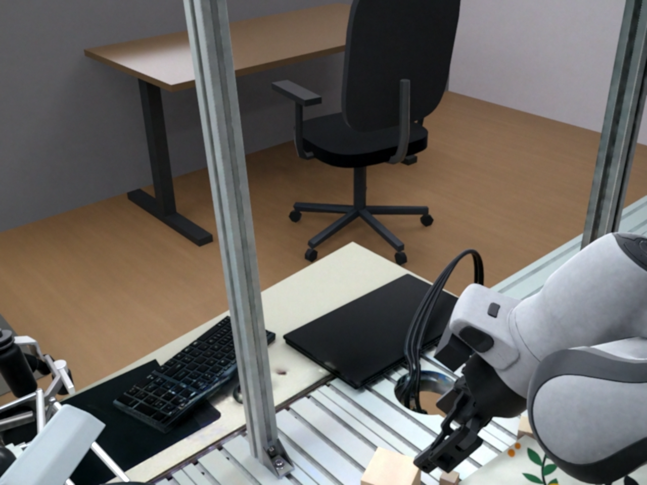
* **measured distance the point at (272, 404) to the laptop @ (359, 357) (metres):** 0.232
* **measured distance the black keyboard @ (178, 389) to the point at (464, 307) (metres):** 0.537
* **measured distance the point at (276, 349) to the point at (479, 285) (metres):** 0.527
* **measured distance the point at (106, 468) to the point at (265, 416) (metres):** 0.226
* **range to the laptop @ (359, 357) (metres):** 1.106
